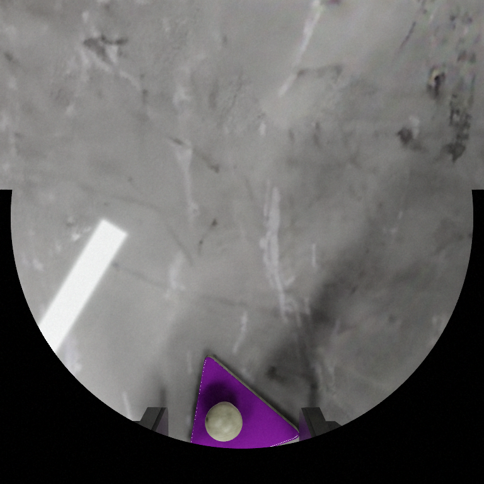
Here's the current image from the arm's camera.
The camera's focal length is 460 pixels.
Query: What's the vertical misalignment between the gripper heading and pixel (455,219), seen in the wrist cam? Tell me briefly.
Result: A correction of 7.7 cm up.
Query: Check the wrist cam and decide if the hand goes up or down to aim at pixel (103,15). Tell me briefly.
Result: Direction: up.
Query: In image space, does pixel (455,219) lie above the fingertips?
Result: Yes.
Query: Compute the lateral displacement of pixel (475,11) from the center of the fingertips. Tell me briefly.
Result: Maybe 8.9 cm right.
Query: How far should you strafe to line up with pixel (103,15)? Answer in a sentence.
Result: It's 4.8 cm left.
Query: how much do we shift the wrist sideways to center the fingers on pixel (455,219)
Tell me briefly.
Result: For pixel (455,219): 8.3 cm right.
